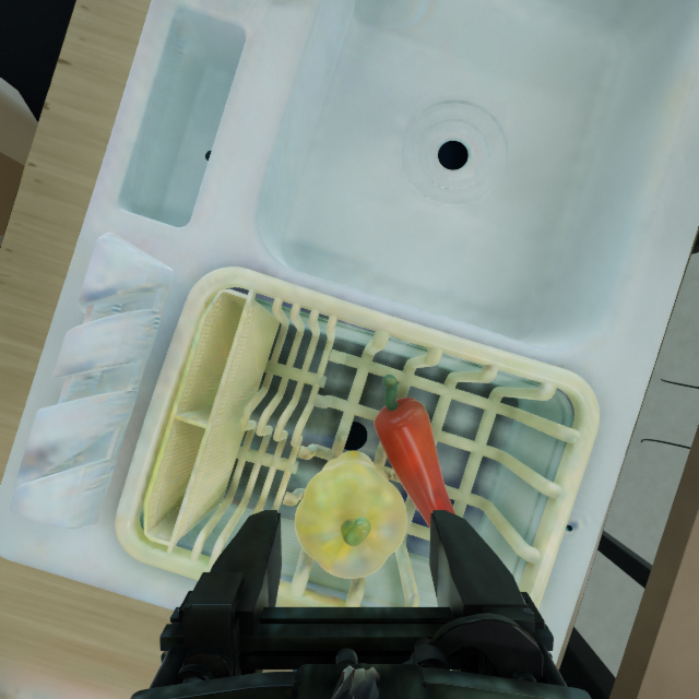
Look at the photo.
Input: What is the distance between the camera and the yellow bell pepper at (348, 487)?
a. 24.4 cm
b. 11.2 cm
c. 16.5 cm
d. 7.6 cm
Output: c
Input: Estimate how far from the lens the yellow dish rack at (215, 380) is.
a. 34.8 cm
b. 61.8 cm
c. 19.6 cm
d. 11.0 cm
Output: c
Input: Out of the red pepper at (426, 486) and the spot at (301, 524), which is closer in?
a. the red pepper at (426, 486)
b. the spot at (301, 524)
Output: b
